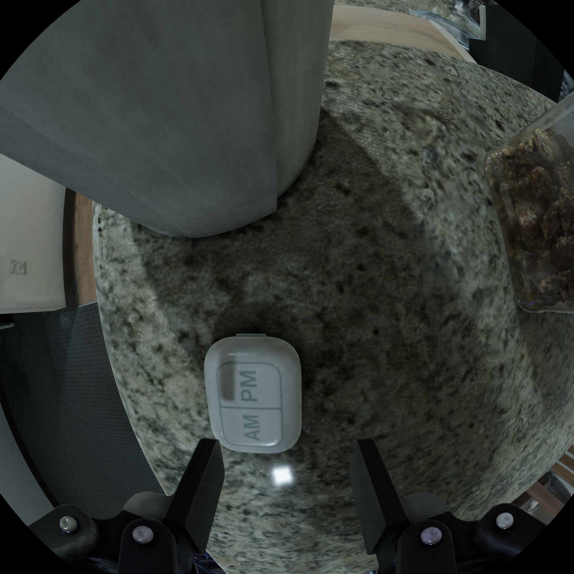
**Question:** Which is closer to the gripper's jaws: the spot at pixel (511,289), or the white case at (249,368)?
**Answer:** white case at (249,368)

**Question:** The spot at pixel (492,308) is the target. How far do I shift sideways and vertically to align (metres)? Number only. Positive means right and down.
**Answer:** (+0.131, -0.043)

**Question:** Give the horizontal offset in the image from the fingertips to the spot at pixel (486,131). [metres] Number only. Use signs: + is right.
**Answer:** +0.160

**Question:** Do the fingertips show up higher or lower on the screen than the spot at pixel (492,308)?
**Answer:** lower

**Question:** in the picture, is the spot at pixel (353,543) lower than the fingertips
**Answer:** yes

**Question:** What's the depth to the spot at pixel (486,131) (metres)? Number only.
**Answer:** 0.120

